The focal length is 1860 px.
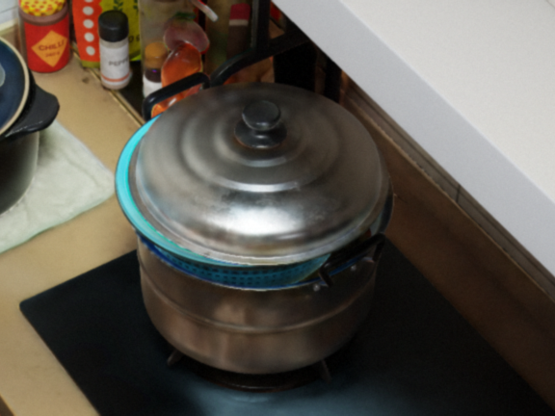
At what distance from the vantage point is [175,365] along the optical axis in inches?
85.20

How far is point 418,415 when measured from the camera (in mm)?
2128

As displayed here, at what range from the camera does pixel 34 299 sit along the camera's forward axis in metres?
2.23

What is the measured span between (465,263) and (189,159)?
1.585 feet

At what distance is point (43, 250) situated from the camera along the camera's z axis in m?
2.29

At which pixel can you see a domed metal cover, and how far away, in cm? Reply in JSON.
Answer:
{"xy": [292, 172], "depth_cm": 195.0}

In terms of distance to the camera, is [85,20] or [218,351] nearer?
[218,351]

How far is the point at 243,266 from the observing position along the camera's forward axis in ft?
6.33

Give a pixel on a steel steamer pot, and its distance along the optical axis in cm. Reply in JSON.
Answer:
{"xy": [321, 304], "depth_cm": 200.2}

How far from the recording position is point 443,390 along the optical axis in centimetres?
215.5

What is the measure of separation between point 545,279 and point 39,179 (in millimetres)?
654

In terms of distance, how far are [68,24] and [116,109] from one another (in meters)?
0.13

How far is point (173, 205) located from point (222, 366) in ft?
0.71

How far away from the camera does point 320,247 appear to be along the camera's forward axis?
194.2 centimetres

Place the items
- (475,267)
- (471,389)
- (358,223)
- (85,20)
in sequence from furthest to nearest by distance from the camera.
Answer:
(85,20)
(475,267)
(471,389)
(358,223)

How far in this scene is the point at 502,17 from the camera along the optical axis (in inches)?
57.58

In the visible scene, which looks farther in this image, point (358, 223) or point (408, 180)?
point (408, 180)

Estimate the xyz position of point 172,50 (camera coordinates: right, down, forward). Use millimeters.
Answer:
(-133, -200, 2364)

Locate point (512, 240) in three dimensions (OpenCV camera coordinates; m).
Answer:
(0.281, 0.039, 2.233)

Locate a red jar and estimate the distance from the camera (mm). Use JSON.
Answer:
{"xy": [50, 57], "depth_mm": 2494}
